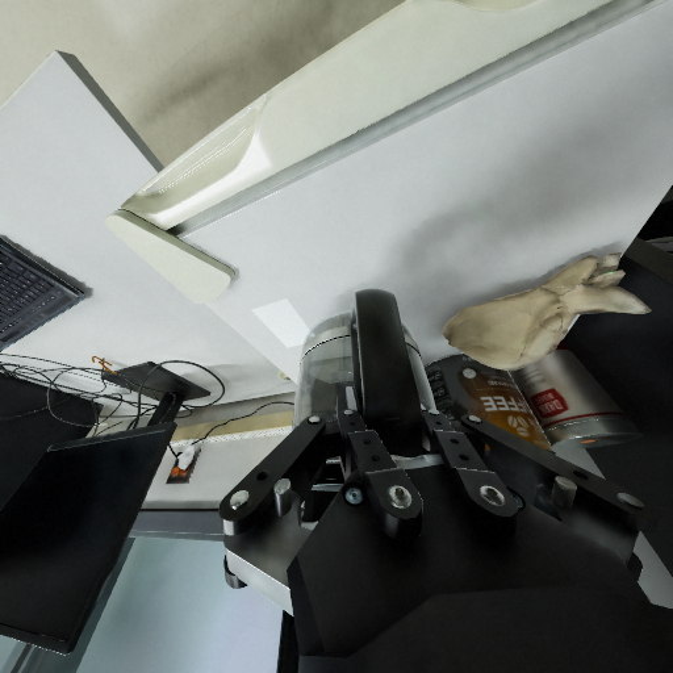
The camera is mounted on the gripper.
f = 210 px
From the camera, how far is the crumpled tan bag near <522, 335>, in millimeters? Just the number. 243
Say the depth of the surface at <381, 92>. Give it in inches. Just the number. 5.5
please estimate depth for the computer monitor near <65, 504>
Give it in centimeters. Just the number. 49.4
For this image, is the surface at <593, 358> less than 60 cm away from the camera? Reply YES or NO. YES.
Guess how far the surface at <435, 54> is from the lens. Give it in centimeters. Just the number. 12.9
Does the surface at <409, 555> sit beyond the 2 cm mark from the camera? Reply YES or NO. YES.
